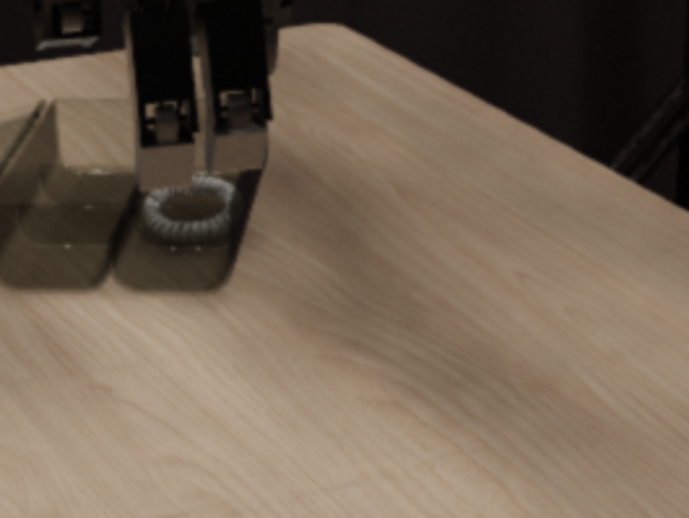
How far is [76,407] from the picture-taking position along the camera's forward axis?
872 millimetres

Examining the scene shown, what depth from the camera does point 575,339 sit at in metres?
0.935

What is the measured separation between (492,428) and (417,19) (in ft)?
5.696

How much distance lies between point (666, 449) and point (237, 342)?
0.212 m

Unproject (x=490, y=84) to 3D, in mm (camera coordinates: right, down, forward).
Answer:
(187, -224, 2620)

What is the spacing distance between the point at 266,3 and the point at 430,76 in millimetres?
365

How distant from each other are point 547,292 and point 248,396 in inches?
7.15

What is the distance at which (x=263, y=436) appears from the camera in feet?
2.774

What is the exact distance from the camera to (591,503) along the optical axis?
2.590ft

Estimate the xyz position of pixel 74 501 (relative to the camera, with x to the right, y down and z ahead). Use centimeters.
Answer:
(-10.7, 9.5, 79.3)

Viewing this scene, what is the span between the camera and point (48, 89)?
1.312 meters

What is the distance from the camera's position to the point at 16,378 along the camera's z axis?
35.44 inches

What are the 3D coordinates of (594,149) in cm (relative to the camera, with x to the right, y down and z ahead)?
(33.3, -14.6, 272.8)

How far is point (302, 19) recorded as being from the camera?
2.465 metres

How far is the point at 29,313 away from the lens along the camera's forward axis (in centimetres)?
96.9

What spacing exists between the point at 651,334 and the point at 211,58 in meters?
0.252

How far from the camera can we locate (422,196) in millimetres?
1117
